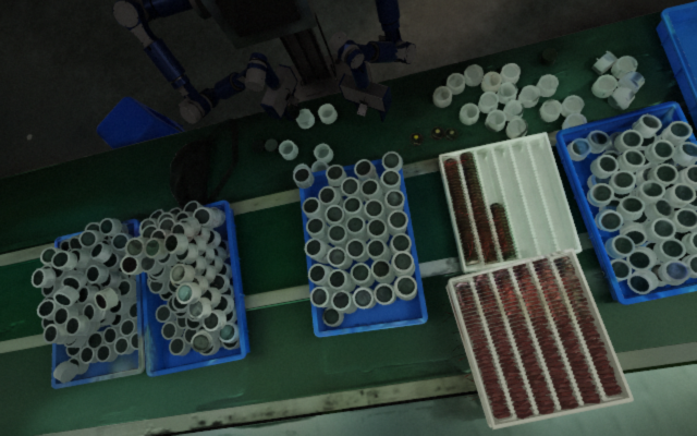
Q: Which one is farther, camera-wise: the surface at (248, 132) or the cup at (673, 246)?
A: My answer is the surface at (248, 132).
Q: Tell me how far it is between the surface at (282, 141) and the cup at (673, 246). Answer in metres.
A: roughly 1.30 meters
Q: I want to know how far the white tray at (539, 190) is from the camera. Answer in metres.
A: The depth is 1.29 meters.
